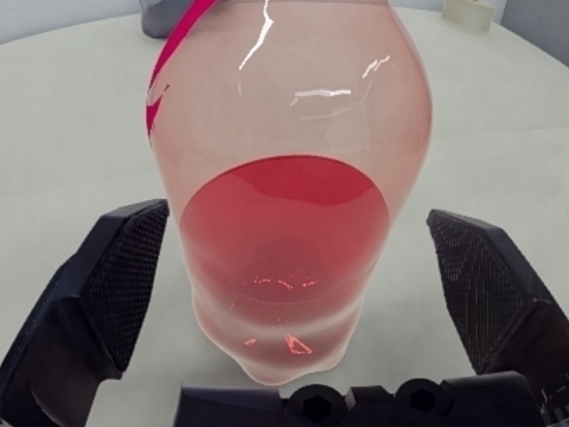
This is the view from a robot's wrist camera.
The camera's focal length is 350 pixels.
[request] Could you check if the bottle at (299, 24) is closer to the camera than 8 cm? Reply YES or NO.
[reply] YES.
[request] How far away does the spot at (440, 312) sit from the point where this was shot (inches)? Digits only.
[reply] 5.9
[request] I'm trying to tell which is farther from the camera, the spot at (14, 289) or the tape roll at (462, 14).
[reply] tape roll at (462, 14)
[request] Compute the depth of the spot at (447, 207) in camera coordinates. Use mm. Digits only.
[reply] 197
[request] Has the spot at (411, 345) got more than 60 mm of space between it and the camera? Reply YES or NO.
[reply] YES.
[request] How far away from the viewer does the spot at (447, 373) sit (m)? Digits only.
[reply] 0.129
